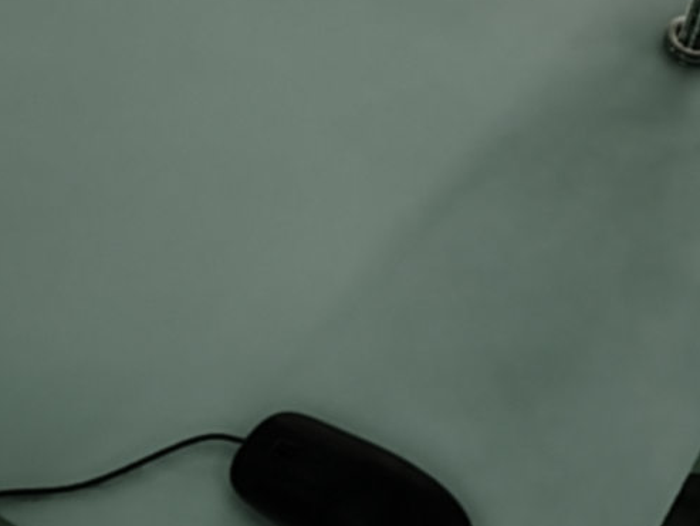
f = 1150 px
Can you tell me which is farther away, the black computer mouse at (348, 491) or the large silver bolt at (697, 27)? Answer: The large silver bolt
Quick one: depth of the point at (93, 482)? Answer: About 51.3 cm
Check whether the distance from the camera to the point at (210, 508) is below 40 cm. True or false? Answer: False
When you look at this photo, can you tell me which of the two, the point at (311, 121) or the point at (365, 448), is positioned farther away from the camera that took it? Answer: The point at (311, 121)
